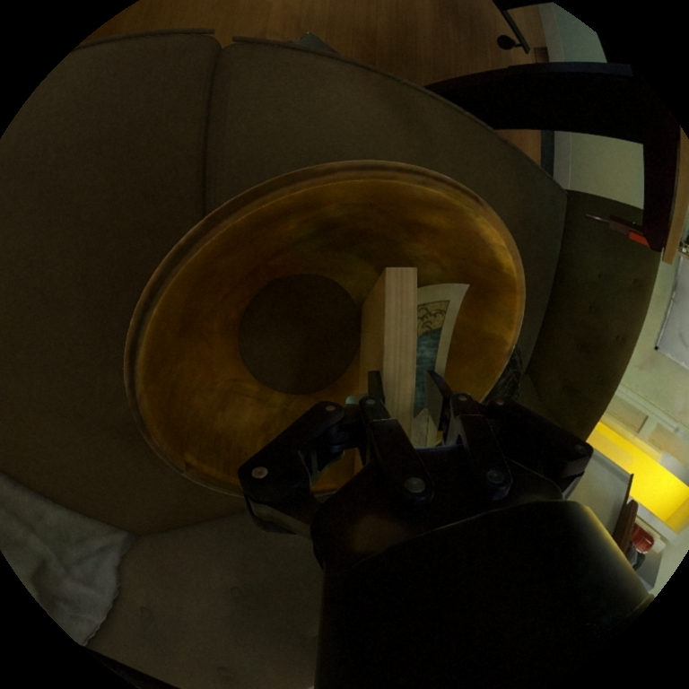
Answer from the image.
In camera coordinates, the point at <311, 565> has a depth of 335 millimeters.
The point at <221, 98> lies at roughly 140 millimeters from the camera.
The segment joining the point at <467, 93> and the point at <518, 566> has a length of 563 millimeters.
